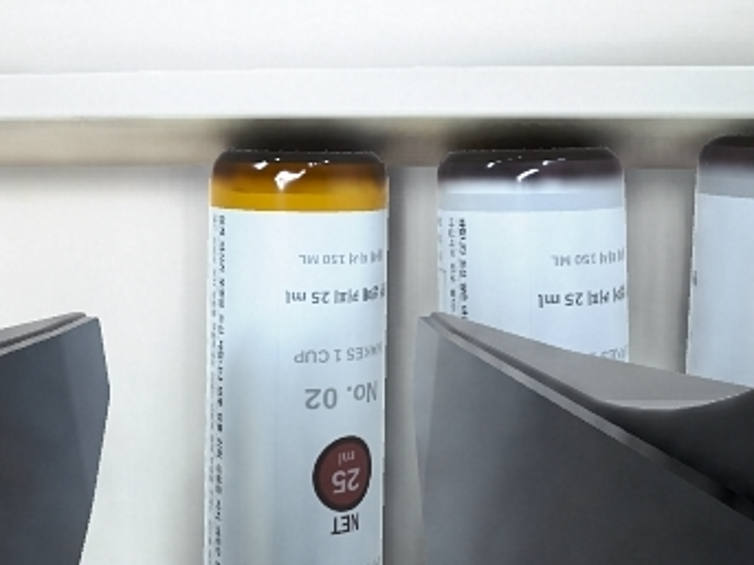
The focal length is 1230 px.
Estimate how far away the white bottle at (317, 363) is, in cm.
16.0
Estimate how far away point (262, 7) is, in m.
0.178
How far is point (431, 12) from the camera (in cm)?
17.3
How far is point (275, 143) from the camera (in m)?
0.166
